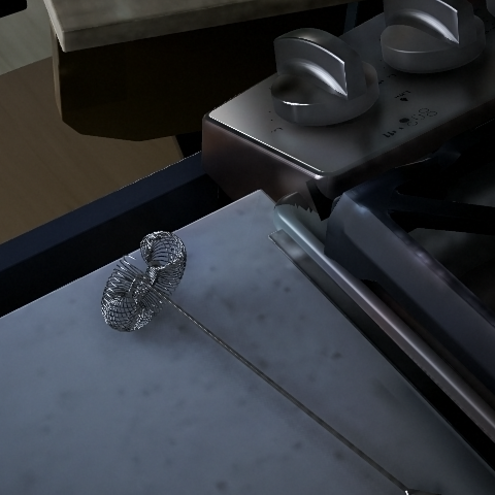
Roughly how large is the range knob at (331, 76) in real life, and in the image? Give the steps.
Real size ≈ 4.8 cm
Endpoints: (278, 76), (377, 76)
Size in the image = 377 - 278 = 99 px
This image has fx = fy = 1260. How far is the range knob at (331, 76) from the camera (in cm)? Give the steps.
Distance from the camera = focal length · real size / size in the image = 1260 · 4.8 / 99 = 61.1 cm
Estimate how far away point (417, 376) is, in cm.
51.0
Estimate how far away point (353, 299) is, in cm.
53.8
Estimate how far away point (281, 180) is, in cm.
58.0
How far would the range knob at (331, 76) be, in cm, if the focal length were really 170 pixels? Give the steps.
Distance from the camera = focal length · real size / size in the image = 170 · 4.8 / 99 = 8.2 cm
